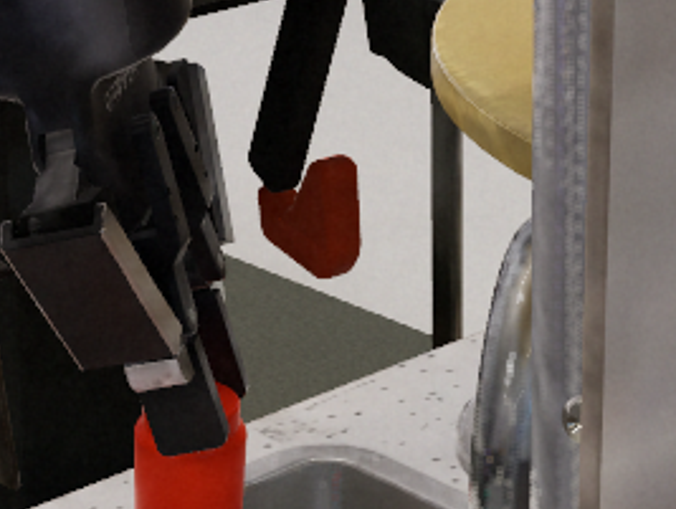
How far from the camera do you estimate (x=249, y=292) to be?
8.312ft

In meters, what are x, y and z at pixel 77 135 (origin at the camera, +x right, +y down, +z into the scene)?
(-0.074, -0.034, 0.763)

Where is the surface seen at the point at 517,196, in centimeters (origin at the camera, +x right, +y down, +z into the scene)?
(18.6, -6.0, 277.9)

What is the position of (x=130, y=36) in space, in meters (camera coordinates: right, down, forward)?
(-0.059, -0.061, 0.763)

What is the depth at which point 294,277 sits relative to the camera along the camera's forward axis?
2.575 metres

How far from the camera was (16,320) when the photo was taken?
3.734 ft

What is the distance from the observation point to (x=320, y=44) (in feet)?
3.956

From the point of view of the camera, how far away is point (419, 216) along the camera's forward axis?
2725 mm

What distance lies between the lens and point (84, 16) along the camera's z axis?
0.755 m

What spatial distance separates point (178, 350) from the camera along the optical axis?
0.783 metres

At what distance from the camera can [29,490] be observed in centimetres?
116.9

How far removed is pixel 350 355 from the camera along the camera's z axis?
240.0cm
